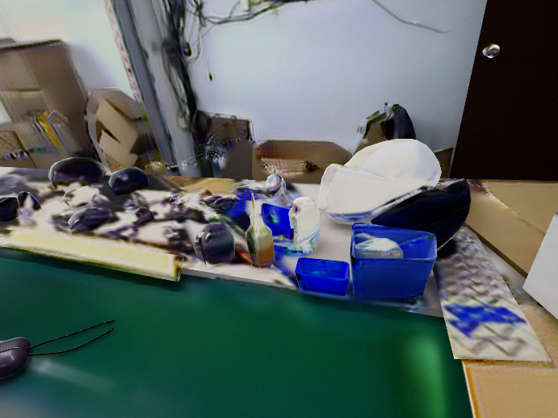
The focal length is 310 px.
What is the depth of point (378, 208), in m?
0.685
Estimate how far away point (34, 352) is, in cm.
58.7
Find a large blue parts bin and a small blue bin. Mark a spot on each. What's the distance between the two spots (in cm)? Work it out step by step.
Large blue parts bin: at (377, 273), depth ≈ 55.1 cm
Small blue bin: at (310, 276), depth ≈ 59.2 cm
Offset in the image plane ≈ 11.5 cm
Depth offset = 59.2 − 55.1 = 4.1 cm
Distance = √(offset in the image plane² + depth offset²) = √(11.5² + 4.1²) = 12.2 cm
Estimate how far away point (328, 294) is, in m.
0.610
